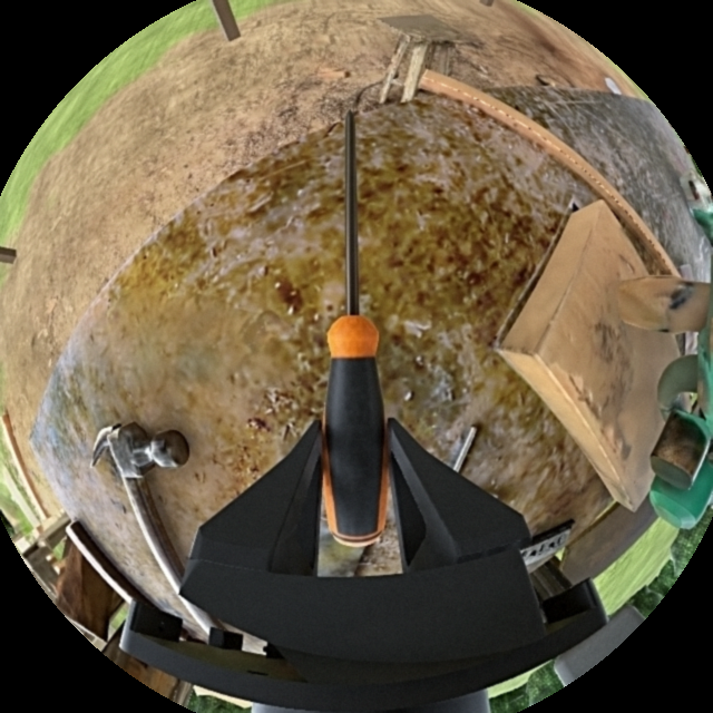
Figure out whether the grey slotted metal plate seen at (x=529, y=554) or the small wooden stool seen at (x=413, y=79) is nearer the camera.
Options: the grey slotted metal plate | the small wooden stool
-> the grey slotted metal plate
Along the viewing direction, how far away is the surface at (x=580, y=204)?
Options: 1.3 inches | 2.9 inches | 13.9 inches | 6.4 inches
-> 6.4 inches
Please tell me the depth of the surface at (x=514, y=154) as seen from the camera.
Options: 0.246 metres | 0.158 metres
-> 0.158 metres
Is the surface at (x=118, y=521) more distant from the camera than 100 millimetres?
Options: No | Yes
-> Yes
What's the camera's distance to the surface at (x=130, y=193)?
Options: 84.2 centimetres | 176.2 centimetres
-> 84.2 centimetres
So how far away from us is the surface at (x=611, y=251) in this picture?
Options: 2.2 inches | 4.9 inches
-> 4.9 inches
